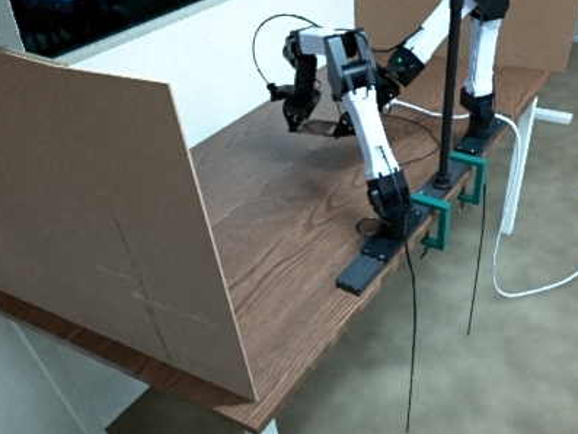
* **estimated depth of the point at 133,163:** 0.70 metres
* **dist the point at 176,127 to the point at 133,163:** 0.12 metres
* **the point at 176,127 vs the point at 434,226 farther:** The point at 434,226
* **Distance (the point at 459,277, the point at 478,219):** 0.42 metres
